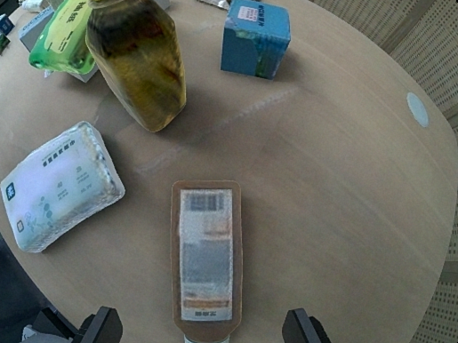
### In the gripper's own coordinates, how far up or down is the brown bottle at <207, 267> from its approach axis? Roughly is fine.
Down 0.01 meters

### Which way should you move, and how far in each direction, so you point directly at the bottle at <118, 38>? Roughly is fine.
Left 0.05 meters; up 0.15 meters

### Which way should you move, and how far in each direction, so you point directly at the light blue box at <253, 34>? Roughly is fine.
Right 0.05 meters; up 0.20 meters

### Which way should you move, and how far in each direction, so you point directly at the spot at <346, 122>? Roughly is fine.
Right 0.19 meters; up 0.11 meters

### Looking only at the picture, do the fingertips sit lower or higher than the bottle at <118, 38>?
Lower

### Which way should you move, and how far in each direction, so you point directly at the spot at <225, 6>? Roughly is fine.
Right 0.03 meters; up 0.32 meters

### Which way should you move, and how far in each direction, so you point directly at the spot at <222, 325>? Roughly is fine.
Right 0.02 meters; down 0.06 meters

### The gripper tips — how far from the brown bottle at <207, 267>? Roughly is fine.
Around 0.06 meters

